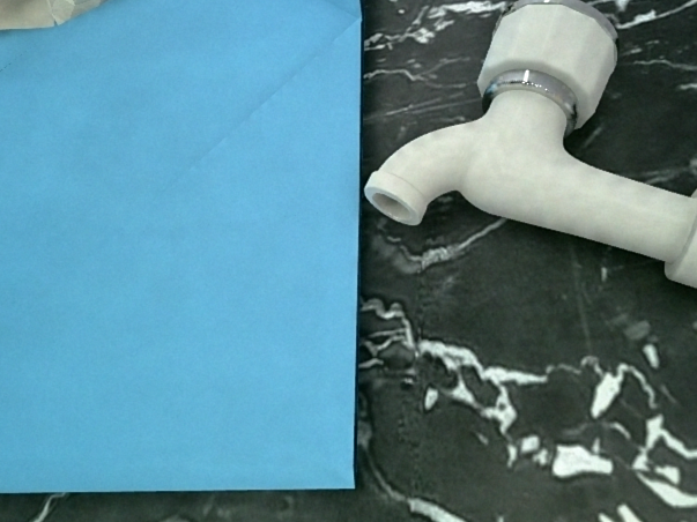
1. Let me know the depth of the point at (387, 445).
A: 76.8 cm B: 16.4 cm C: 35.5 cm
B: 16.4 cm
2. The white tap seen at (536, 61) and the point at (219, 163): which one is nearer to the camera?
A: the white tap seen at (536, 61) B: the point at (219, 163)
A: the white tap seen at (536, 61)
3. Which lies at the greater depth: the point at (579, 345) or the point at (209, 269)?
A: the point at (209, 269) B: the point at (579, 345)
A: the point at (209, 269)
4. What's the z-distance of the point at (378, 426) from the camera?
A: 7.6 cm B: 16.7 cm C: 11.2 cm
B: 16.7 cm
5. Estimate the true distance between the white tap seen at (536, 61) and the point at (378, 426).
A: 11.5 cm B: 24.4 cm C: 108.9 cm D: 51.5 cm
A: 11.5 cm
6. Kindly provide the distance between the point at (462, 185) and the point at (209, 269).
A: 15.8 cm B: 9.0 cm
B: 9.0 cm
